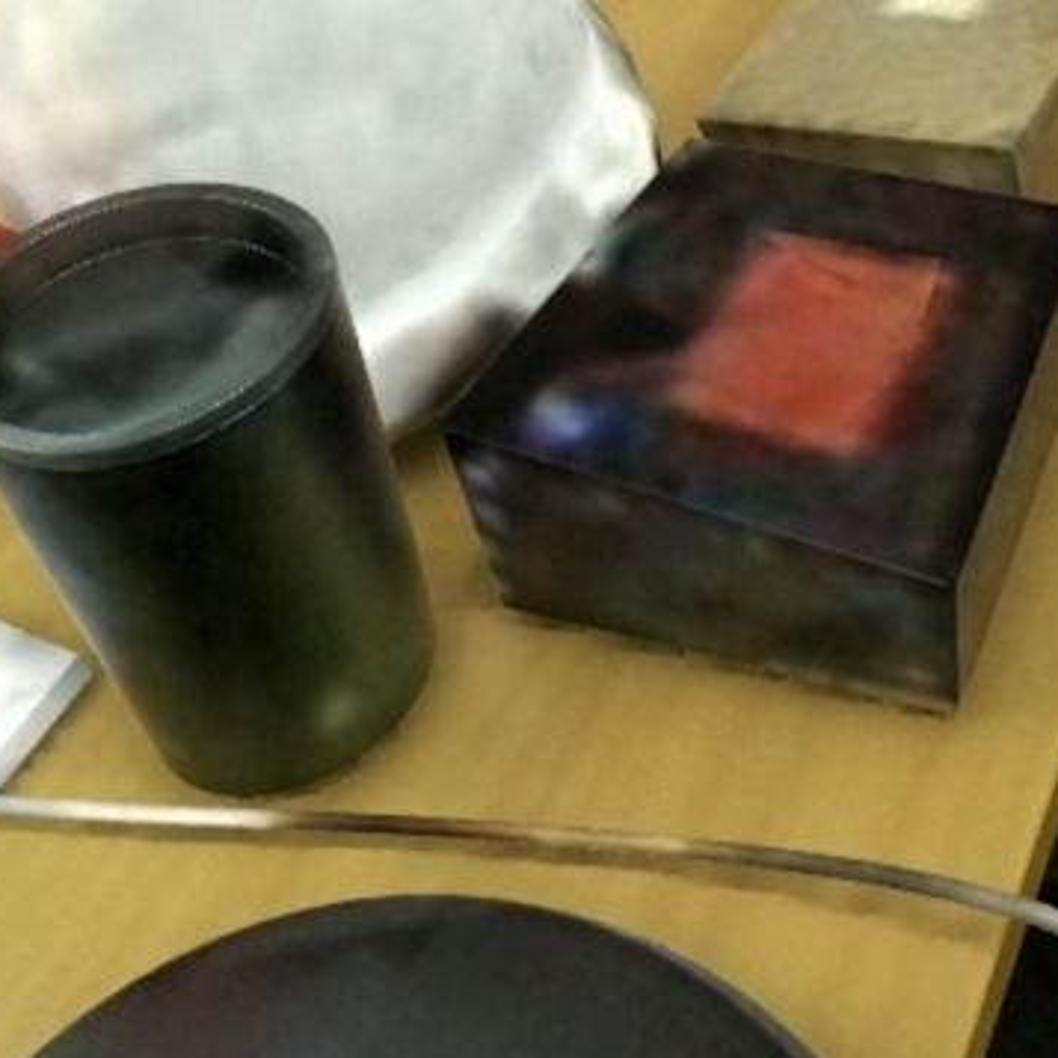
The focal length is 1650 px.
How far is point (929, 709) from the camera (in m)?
0.359
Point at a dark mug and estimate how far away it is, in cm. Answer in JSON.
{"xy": [247, 475], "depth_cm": 30.5}
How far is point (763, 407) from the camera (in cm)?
35.5
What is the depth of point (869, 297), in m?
0.371
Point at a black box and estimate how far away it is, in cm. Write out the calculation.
Pixel: (668, 463)
Edges: (509, 340), (1044, 468)
Apparent span = sqrt((1044 - 509)^2 + (468 - 340)^2) = 550 px
True span: about 12.4 cm
Depth = focal length * true span / apparent span = 1650 * 12.4 / 550 = 37.2 cm
